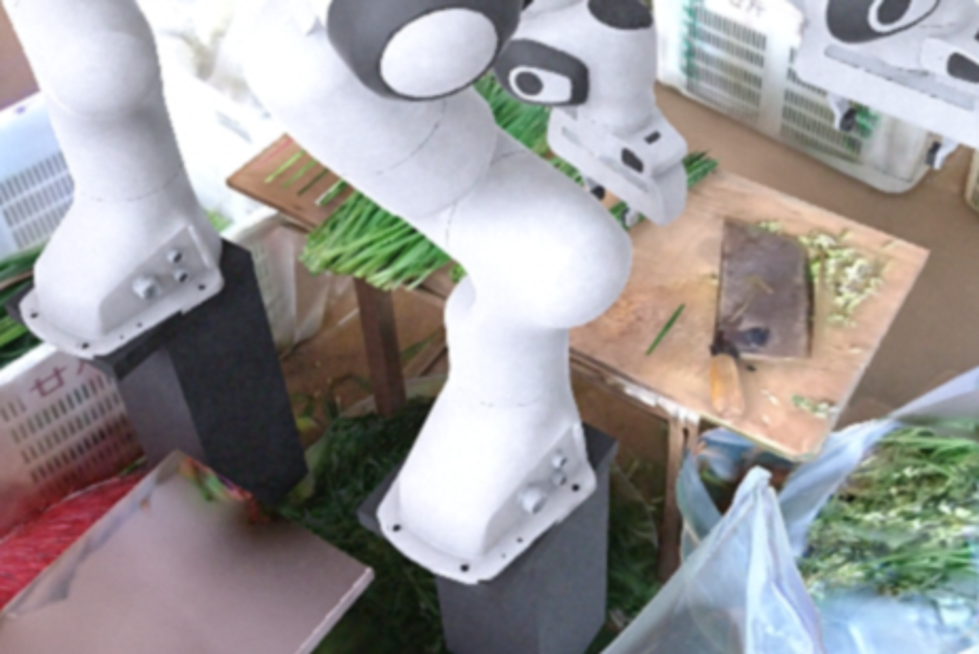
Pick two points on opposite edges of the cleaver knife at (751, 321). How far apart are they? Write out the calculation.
Real size: about 11.4 cm
Edge pixels: (714, 317), (814, 328)
Size in the image = sqrt((814 - 714)^2 + (328 - 317)^2) = 101 px
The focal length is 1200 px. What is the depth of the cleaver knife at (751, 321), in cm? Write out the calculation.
Depth = focal length * real size / size in the image = 1200 * 11.4 / 101 = 135.4 cm
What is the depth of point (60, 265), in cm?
127.5
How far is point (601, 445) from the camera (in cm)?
122.3
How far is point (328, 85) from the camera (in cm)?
72.8
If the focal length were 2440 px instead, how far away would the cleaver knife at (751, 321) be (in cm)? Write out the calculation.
Depth = focal length * real size / size in the image = 2440 * 11.4 / 101 = 275.4 cm
